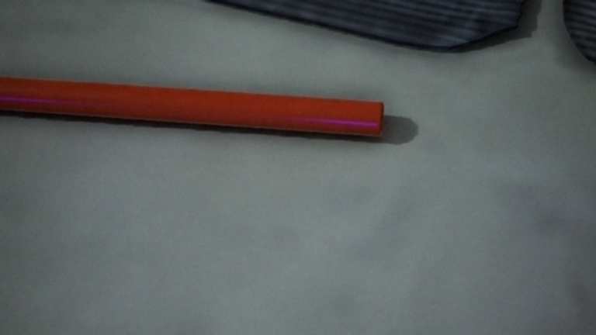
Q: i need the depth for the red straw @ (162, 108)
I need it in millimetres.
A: The red straw @ (162, 108) sits about 308mm away.
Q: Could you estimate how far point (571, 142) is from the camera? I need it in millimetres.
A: Estimated at 305mm.
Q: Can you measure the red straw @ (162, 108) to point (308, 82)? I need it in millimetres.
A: 39mm
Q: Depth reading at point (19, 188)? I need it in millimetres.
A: Roughly 306mm.
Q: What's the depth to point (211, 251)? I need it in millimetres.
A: 293mm or so.
